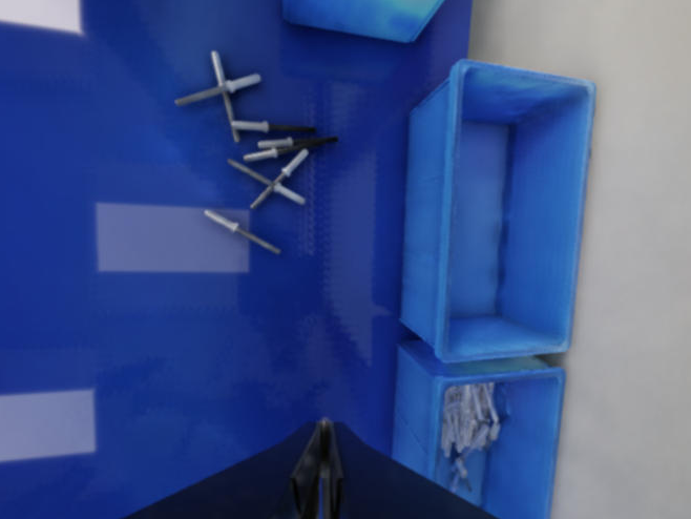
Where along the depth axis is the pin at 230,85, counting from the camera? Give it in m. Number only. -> 0.14
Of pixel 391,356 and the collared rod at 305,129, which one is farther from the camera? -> pixel 391,356
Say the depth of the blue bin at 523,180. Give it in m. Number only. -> 0.18
